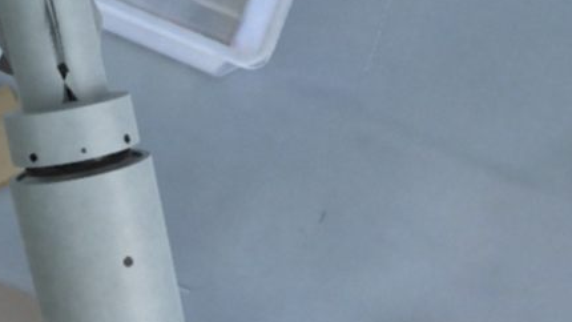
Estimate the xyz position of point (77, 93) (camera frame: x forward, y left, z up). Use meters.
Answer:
(0.313, 0.073, 0.023)

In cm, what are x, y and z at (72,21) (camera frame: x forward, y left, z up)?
(31.0, 7.4, 4.8)

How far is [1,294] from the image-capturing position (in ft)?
4.823

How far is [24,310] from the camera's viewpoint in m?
1.471

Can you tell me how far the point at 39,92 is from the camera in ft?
1.020

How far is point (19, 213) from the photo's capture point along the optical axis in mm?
319

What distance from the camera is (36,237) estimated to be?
315 millimetres

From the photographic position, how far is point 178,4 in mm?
884

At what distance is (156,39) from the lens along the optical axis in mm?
830

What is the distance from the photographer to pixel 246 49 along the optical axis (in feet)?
2.734

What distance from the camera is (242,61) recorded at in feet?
2.580
